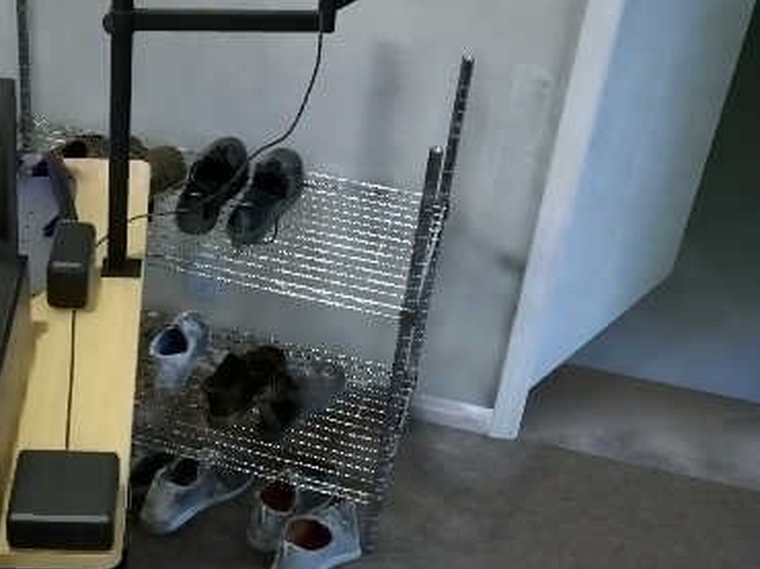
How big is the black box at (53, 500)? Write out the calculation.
Real size ~ 11.2 cm
Opposite edges: (8, 500), (118, 500)
Size in pixels = 118 - 8 = 110 px
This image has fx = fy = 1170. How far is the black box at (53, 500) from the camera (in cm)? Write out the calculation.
Depth = focal length * real size / size in pixels = 1170 * 11.2 / 110 = 119.1 cm
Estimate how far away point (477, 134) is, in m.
2.259
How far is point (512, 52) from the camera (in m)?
2.159
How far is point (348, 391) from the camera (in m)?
2.642
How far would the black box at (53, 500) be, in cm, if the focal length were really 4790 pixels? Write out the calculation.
Depth = focal length * real size / size in pixels = 4790 * 11.2 / 110 = 487.7 cm
